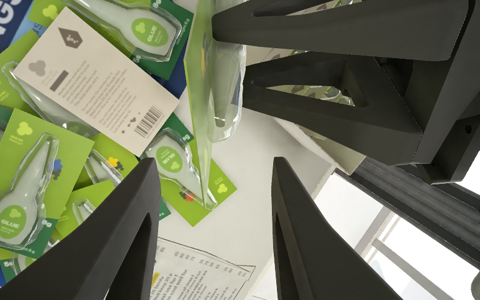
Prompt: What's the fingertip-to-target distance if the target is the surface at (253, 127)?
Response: Estimated at 28.7 cm.

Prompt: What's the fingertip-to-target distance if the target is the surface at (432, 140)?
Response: Estimated at 8.9 cm.

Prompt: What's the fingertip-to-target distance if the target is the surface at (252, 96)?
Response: Estimated at 5.2 cm.

